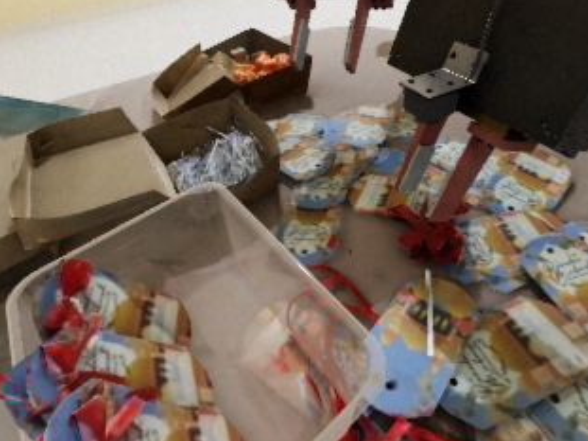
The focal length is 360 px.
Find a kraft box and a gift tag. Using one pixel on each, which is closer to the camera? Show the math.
Kraft box: at (76, 184), depth ~ 33.3 cm
Gift tag: at (155, 322), depth ~ 24.4 cm
Compare the depths: 24.4 < 33.3
Answer: gift tag
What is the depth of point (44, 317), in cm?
19.2
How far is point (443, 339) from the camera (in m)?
0.24
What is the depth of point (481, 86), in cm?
20.9
